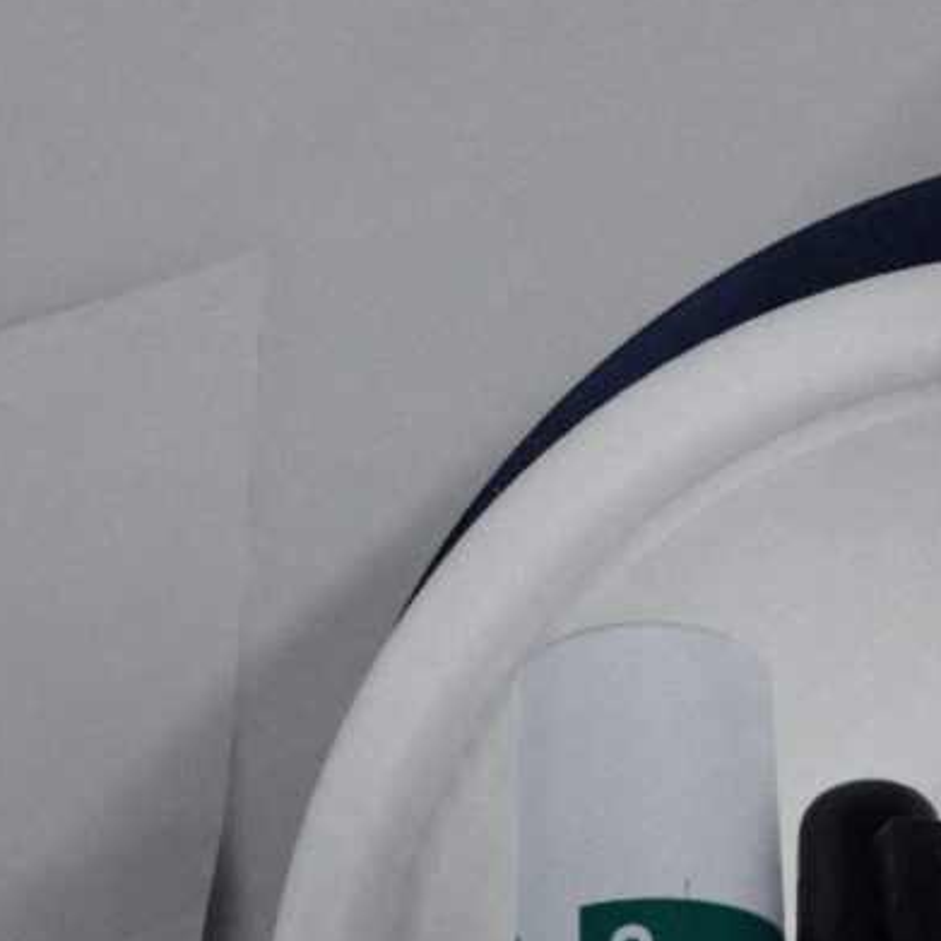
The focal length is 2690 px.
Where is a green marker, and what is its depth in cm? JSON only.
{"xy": [675, 800], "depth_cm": 16.7}
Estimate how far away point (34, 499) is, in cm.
41.2
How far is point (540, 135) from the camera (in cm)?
40.7
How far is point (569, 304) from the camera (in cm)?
39.3
